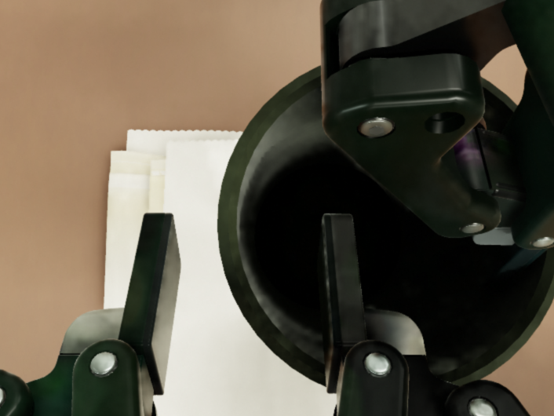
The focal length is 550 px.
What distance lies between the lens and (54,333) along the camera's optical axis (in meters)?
0.439

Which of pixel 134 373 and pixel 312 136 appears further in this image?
pixel 312 136

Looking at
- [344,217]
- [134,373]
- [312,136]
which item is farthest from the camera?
[312,136]

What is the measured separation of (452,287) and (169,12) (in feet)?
1.156

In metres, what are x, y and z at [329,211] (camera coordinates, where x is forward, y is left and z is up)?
(0.304, -0.029, -0.002)

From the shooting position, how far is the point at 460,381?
138mm

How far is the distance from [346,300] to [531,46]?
0.206ft

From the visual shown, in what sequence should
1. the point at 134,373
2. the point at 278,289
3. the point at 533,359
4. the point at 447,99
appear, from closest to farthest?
the point at 447,99, the point at 134,373, the point at 278,289, the point at 533,359

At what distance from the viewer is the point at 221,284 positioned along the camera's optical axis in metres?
0.419

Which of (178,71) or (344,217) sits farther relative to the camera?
(178,71)

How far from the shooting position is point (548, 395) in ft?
1.453

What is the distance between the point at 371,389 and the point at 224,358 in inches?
13.07

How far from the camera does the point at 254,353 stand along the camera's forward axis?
0.417 m

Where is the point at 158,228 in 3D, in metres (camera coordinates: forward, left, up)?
(0.131, 0.028, -0.005)

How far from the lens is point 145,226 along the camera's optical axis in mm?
131

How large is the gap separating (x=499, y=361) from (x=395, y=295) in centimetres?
12.2

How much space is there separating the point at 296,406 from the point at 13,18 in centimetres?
38.6

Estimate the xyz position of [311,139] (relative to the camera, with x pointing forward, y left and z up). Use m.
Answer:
(0.222, -0.014, 0.028)

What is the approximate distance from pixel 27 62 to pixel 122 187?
0.442 ft

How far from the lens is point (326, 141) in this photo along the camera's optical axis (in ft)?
0.784

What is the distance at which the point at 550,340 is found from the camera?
0.445m

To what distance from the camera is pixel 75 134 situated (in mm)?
448

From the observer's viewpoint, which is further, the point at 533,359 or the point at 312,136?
the point at 533,359
